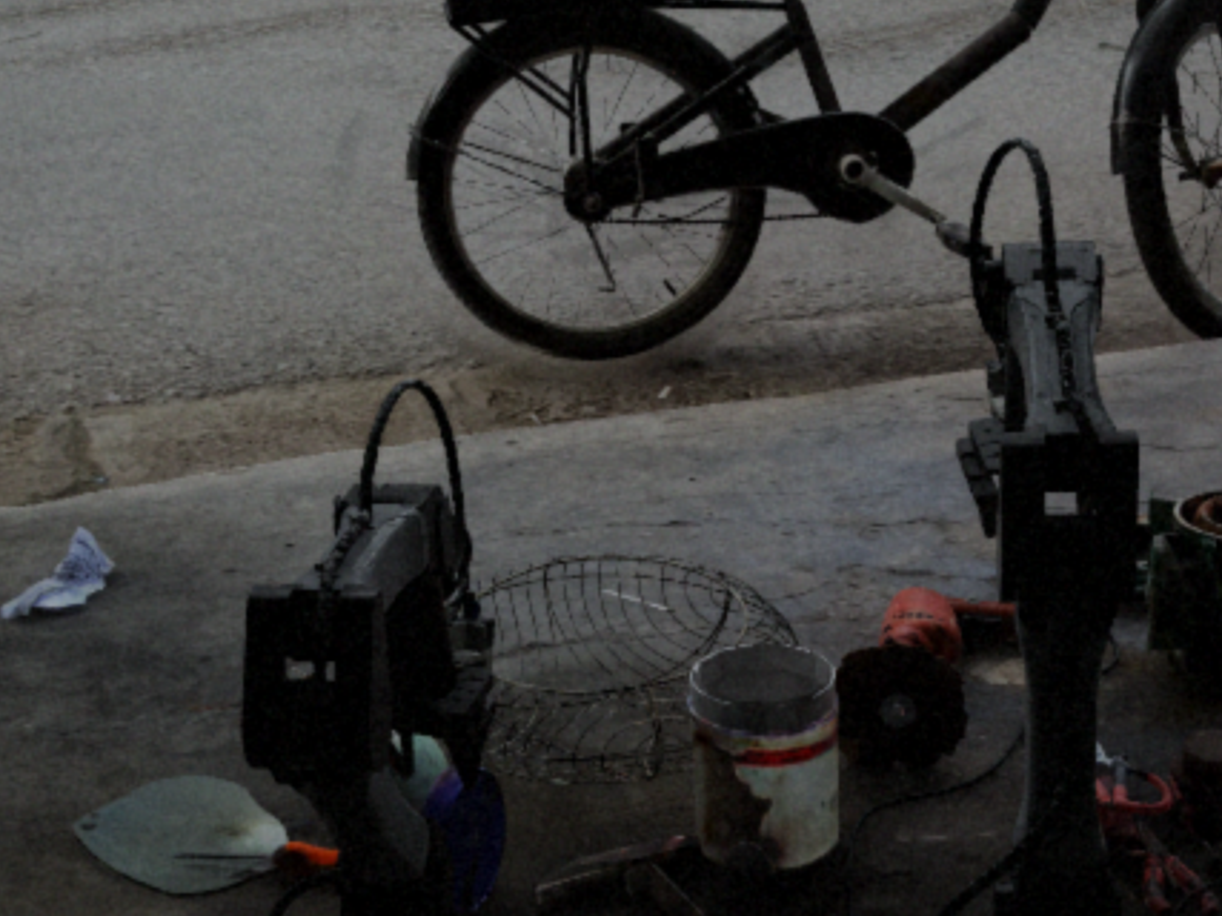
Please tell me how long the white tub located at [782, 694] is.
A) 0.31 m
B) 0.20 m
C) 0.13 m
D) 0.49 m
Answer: B
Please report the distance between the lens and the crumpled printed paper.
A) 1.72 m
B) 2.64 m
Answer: B
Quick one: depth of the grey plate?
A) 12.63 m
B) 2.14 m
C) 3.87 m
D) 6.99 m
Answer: B
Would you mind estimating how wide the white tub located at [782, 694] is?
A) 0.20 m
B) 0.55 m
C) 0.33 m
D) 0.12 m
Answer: D
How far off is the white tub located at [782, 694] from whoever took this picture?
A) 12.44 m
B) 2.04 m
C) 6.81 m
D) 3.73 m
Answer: B
